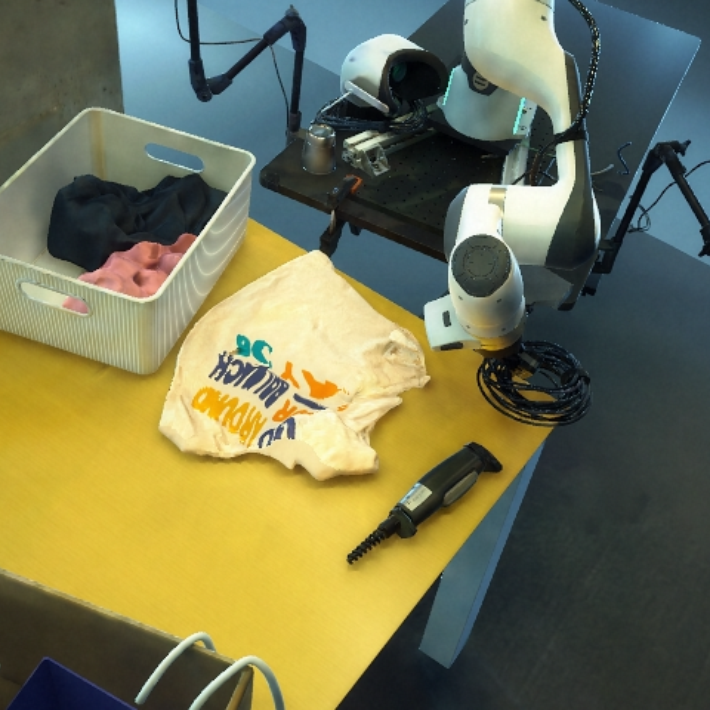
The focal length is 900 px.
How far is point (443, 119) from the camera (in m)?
1.698
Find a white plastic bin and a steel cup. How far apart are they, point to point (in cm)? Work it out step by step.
White plastic bin: at (14, 256), depth ≈ 134.1 cm
Steel cup: at (314, 156), depth ≈ 158.4 cm
Gap in the image plane ≈ 46.2 cm
Depth gap = 158.4 - 134.1 = 24.3 cm
Distance = √(gap in the image plane² + depth gap²) = √(46.2² + 24.3²) = 52.2 cm
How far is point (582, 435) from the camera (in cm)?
243.8
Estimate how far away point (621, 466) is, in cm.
238.7
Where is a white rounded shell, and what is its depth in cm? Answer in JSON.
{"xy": [377, 88], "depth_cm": 160.2}
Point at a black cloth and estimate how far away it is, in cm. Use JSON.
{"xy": [104, 218], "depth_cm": 134.0}
